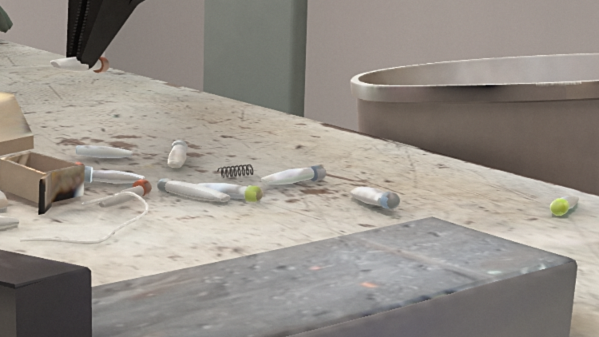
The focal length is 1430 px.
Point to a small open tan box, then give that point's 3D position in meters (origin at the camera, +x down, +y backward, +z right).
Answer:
[68,183], at (0.005, -0.504, -0.082)

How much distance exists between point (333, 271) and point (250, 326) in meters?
0.05

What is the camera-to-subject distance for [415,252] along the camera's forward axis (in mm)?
369

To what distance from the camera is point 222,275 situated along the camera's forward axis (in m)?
0.35

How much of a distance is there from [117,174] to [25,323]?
0.856 feet

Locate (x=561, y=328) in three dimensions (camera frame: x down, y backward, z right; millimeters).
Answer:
(41, -367, 67)

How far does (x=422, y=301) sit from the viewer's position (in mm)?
332

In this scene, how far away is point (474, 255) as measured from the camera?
1.203 ft

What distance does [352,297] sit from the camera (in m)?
0.33

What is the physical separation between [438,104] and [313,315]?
0.30 meters

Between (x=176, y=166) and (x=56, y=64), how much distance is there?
0.09 metres

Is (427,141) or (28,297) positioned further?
(427,141)

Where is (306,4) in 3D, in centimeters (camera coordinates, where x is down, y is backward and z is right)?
(-26.5, -231.7, 1.1)

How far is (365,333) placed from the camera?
1.054ft

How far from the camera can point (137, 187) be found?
51.6 centimetres

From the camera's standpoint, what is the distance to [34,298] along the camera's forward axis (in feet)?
0.90

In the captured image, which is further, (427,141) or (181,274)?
(427,141)

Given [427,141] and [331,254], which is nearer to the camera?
[331,254]
